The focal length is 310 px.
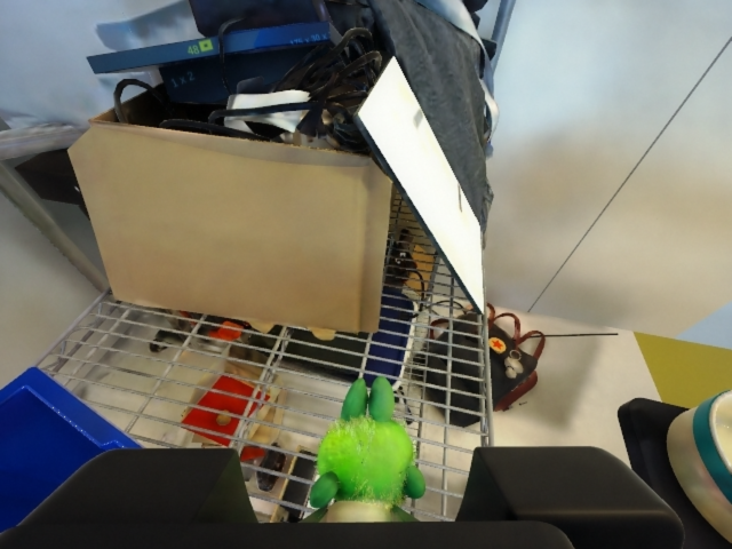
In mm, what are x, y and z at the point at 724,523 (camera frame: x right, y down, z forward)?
(275, 191, 237)

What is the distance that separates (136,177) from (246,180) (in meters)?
0.13

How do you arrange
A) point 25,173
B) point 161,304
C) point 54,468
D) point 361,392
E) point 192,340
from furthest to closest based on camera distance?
point 192,340, point 25,173, point 161,304, point 54,468, point 361,392

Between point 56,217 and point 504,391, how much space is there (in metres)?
1.44

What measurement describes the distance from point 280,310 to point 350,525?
0.38m

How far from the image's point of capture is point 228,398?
0.50 meters

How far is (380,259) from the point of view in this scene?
339 millimetres

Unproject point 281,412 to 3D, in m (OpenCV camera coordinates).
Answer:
(-0.197, 0.323, 0.721)

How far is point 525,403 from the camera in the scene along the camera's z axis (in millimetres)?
1049

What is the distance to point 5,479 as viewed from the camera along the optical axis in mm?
227

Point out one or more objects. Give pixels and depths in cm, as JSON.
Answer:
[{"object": "green plush toy", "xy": [367, 459], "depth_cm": 12.3}, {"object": "cardboard box", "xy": [167, 233], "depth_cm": 37.7}, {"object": "white board", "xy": [396, 148], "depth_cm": 31.5}, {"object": "dark backpack", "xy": [502, 356], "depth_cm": 101.9}]

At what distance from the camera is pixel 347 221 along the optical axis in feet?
1.10

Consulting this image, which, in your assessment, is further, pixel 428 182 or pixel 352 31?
pixel 428 182

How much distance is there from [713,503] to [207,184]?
0.54 m

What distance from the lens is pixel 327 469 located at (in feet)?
0.41

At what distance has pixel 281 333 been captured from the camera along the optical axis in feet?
1.32

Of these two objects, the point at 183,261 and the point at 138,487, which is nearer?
the point at 138,487

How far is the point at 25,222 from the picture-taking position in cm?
82.0
